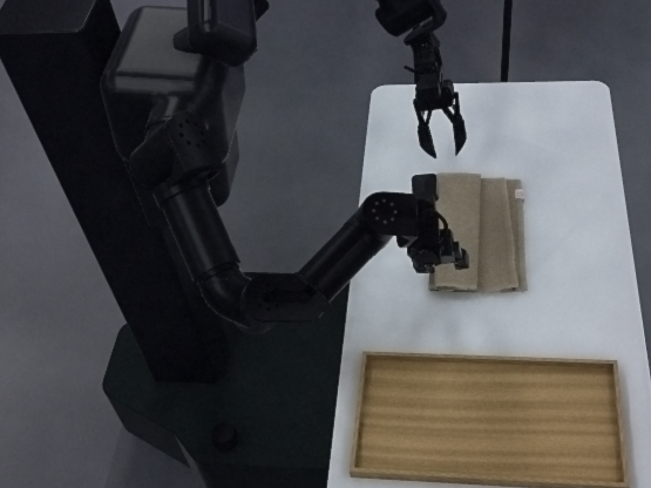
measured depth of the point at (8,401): 282 cm
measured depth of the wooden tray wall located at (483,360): 179 cm
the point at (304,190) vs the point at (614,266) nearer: the point at (614,266)
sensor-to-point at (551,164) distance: 213 cm
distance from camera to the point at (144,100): 160 cm
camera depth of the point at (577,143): 217 cm
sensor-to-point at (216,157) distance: 152 cm
